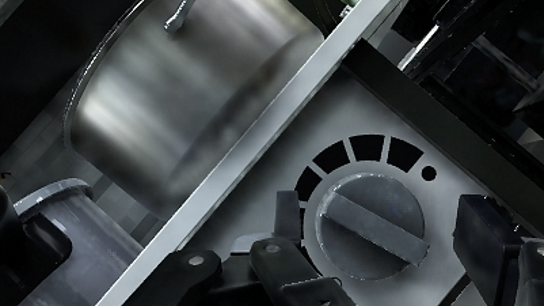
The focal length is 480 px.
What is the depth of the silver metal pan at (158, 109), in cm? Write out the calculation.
True span ≈ 5.7 cm
Edges: (127, 15), (252, 123)
Span in pixels = √((252 - 127)² + (123 - 15)²) = 165 px
Depth = focal length × true span / span in pixels = 480 × 5.7 / 165 = 16.6 cm
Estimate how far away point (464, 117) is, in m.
0.481
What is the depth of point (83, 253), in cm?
28.6
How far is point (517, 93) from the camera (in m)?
0.771
